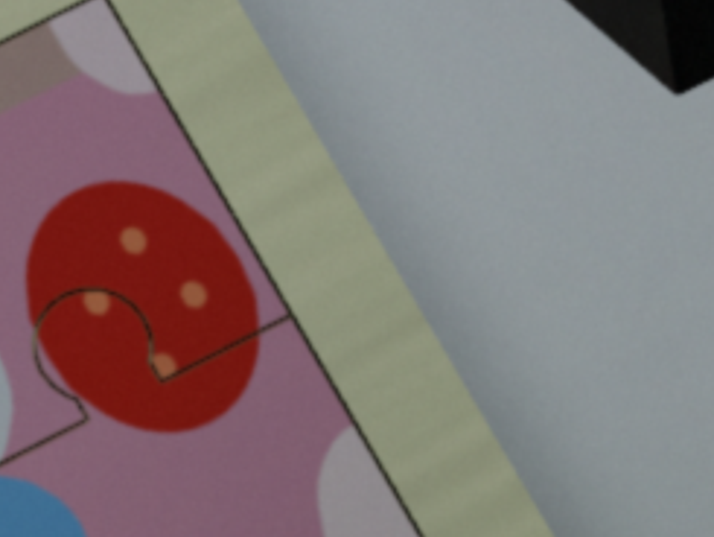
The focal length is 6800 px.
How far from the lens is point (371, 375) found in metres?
0.53

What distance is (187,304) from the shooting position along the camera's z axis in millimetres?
527

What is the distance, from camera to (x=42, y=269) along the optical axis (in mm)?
526

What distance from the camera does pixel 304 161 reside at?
0.53 meters

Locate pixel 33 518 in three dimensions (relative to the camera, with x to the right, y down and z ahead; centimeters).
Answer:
(-2.5, 1.9, 52.1)

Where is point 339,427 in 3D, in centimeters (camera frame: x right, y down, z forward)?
(-0.1, 1.2, 52.5)

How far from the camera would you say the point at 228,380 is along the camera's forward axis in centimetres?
52.5

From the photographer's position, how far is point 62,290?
0.53 m

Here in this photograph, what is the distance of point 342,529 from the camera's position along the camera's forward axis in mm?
523

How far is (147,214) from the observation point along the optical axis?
52.8 cm

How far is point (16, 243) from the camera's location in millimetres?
527
